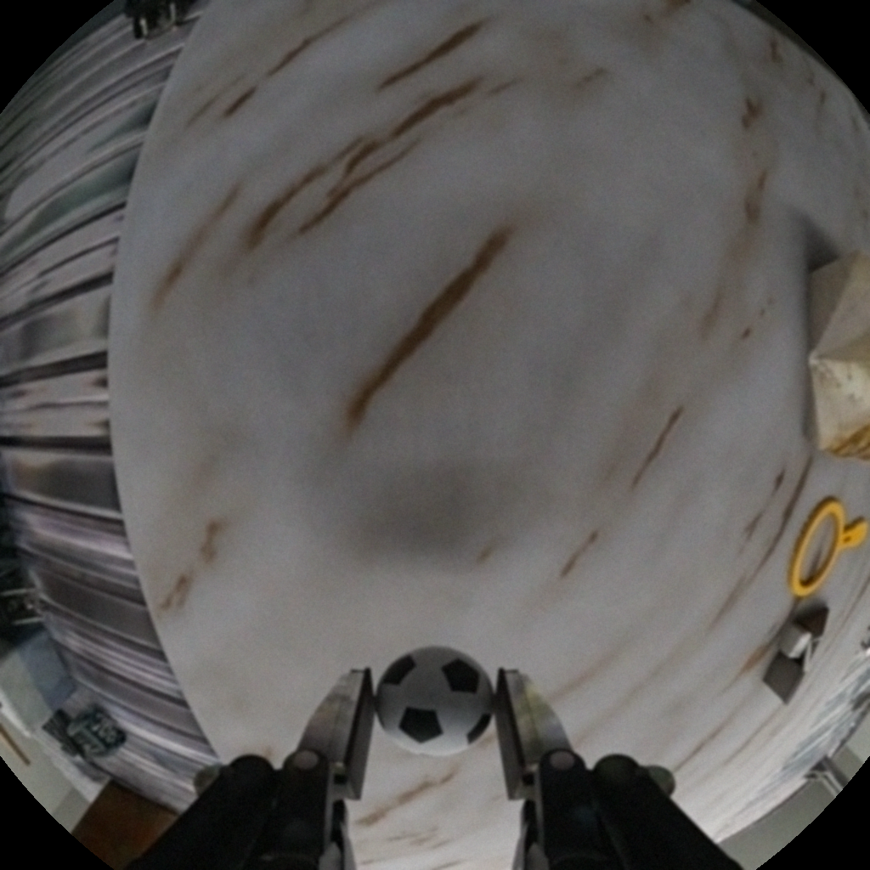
1. Before approaching the small grey bracket located at (780, 678), how far must I move horizontally and vertically to be lined up?
232 millimetres right, then 93 millimetres down
2. Before approaching the yellow bubble ring located at (838, 539), how far must I move horizontally and vertically to be lined up?
262 millimetres right, then 2 millimetres up
3. How far ahead along the tool axis is the yellow bubble ring located at (838, 539) from the TCP?
36 millimetres
4. If I'm looking through this camera, how far away is the small grey bracket located at (780, 678)?
133 millimetres
